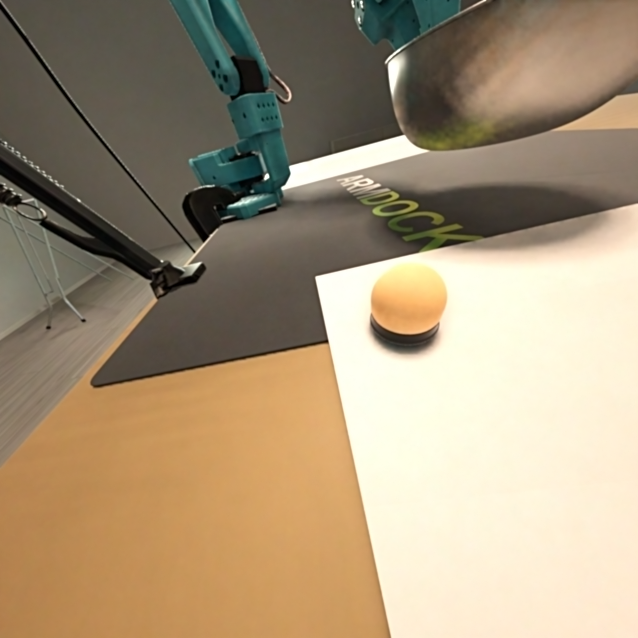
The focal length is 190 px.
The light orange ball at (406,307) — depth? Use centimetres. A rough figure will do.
6 centimeters
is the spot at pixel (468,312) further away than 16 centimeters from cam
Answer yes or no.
No
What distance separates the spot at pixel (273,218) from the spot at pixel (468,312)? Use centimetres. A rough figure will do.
23 centimeters
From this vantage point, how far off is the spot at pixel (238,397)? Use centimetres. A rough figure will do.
7 centimeters
